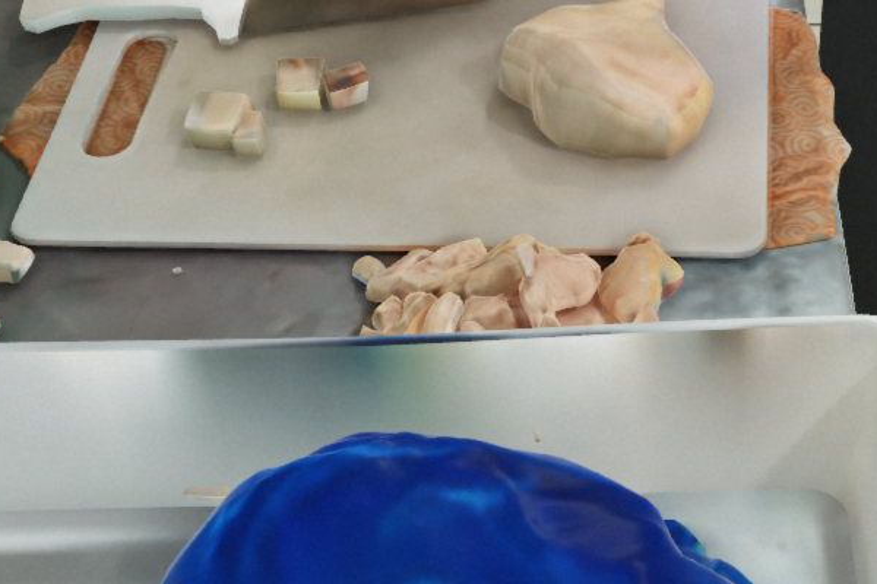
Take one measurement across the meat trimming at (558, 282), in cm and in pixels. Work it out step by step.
Actual size ≈ 2.6 cm
Opposite edges: (544, 254), (571, 306)
Size in the image = √((571 - 544)² + (306 - 254)²) = 59 px
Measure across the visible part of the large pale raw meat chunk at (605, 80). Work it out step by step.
Actual size ≈ 10.8 cm
Opposite edges: (499, 80), (710, 80)
Size in the image = 710 - 499 = 211 px
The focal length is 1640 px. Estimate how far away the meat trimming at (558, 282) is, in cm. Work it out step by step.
Distance = focal length · actual size / size in the image = 1640 · 2.6 / 59 = 72.3 cm
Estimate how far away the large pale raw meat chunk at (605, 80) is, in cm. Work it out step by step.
Distance = focal length · actual size / size in the image = 1640 · 10.8 / 211 = 83.9 cm
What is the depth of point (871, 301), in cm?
117.6
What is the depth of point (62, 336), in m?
0.76
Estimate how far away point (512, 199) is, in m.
0.80
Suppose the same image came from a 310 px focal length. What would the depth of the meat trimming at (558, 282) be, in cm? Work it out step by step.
Distance = focal length · actual size / size in the image = 310 · 2.6 / 59 = 13.7 cm
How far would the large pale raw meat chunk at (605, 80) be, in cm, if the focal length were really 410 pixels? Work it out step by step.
Distance = focal length · actual size / size in the image = 410 · 10.8 / 211 = 21.0 cm
